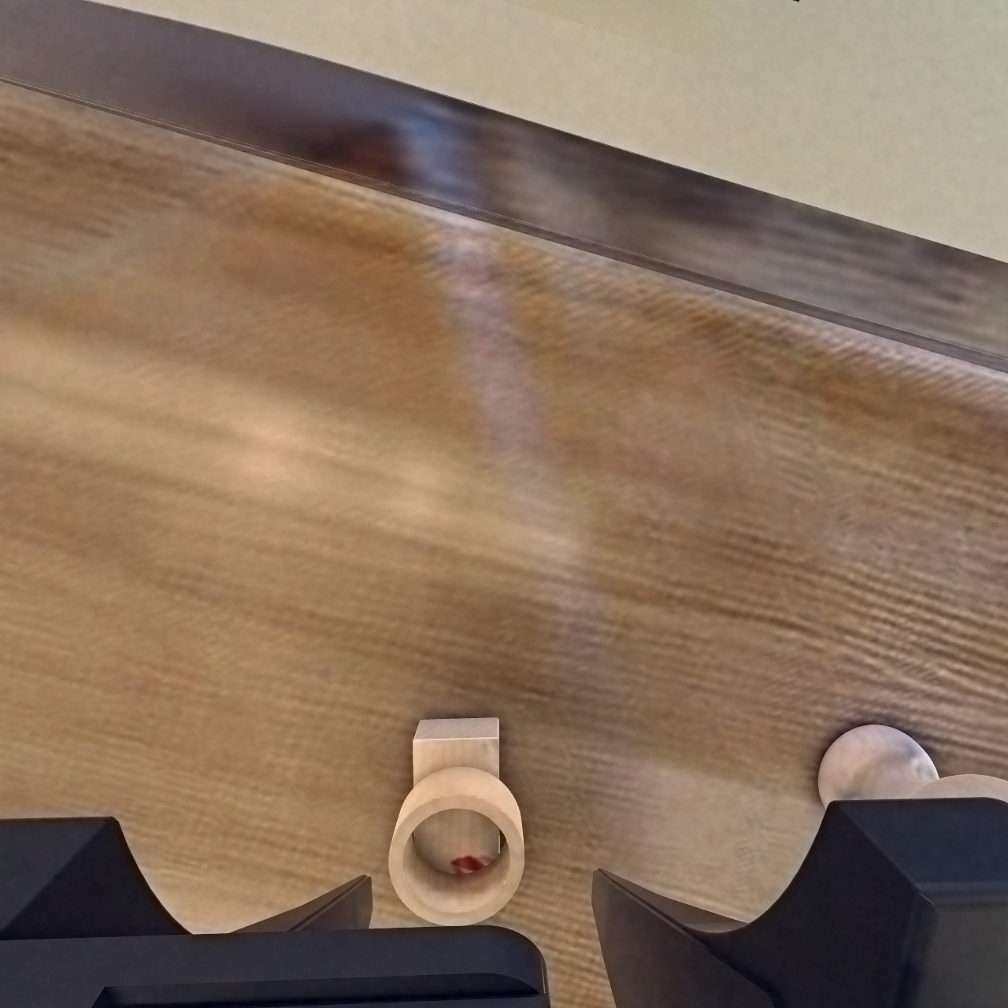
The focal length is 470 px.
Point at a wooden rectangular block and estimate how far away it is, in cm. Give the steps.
Location: (468, 735)
Endpoints: (412, 753), (499, 751)
Size in the image = sqrt((499 - 412)^2 + (753 - 751)^2) = 87 px
Physical size ≈ 2.9 cm
Distance = focal length * physical size / size in the image = 470 * 2.9 / 87 = 15.7 cm
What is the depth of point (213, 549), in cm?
17.1
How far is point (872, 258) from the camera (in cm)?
16.9
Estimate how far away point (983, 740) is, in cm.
18.2
